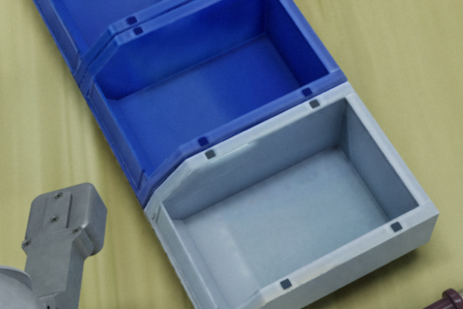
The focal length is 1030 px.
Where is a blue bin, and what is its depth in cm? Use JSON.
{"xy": [203, 83], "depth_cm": 87.6}
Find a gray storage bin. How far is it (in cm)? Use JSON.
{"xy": [317, 215], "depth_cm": 80.9}
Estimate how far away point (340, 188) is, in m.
0.819
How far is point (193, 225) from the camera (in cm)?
81.2
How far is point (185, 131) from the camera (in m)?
0.854
